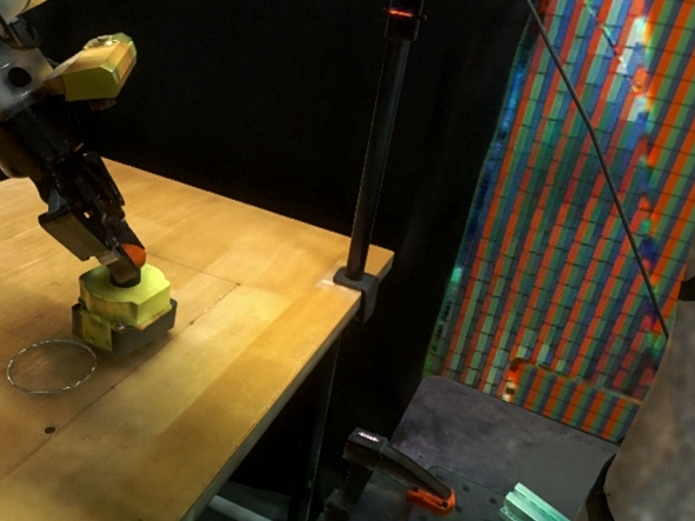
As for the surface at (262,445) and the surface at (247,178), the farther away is the surface at (262,445).
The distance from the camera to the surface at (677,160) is 943mm.
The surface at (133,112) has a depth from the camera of 1034mm.
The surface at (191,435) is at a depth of 531mm.
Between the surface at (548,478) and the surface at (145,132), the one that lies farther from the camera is the surface at (145,132).
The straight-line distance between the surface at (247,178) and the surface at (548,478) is 713mm.
